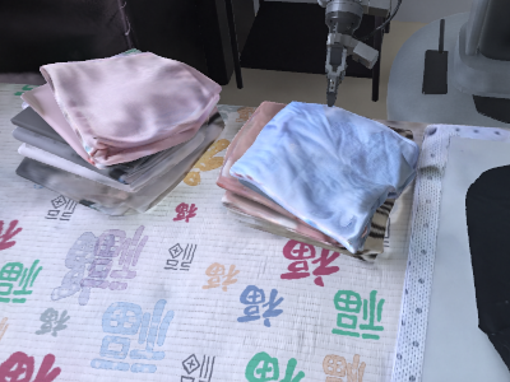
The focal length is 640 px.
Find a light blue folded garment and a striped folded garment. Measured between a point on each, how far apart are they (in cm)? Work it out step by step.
Light blue folded garment: at (329, 154), depth ≈ 118.6 cm
Striped folded garment: at (379, 220), depth ≈ 116.3 cm
Difference across the image ≈ 14.6 cm
Depth difference = 118.6 - 116.3 = 2.3 cm
Distance = sqrt(difference across the image^2 + depth difference^2) = sqrt(14.6^2 + 2.3^2) = 14.8 cm
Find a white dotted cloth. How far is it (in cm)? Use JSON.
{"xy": [426, 241], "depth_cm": 112.4}
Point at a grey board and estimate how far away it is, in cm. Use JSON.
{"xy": [451, 358], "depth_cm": 97.4}
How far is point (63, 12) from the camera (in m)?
1.534
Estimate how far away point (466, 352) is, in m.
0.978
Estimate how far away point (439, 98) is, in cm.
160.7
